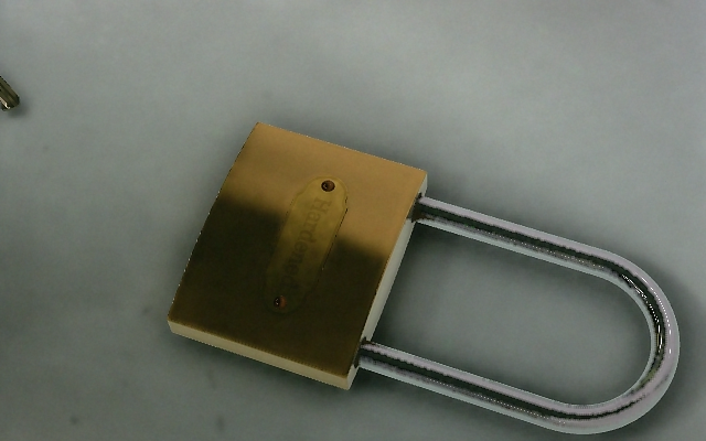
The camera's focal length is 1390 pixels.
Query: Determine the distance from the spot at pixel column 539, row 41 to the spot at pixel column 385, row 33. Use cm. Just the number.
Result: 4
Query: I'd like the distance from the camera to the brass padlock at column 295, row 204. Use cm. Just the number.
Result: 33
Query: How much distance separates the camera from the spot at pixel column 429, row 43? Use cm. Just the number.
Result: 37
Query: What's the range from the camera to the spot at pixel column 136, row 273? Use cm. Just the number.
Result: 34
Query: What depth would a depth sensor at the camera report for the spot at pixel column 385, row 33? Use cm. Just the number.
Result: 37
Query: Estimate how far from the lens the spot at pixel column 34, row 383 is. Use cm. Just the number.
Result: 33
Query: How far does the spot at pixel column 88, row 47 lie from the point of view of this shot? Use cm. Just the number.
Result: 38
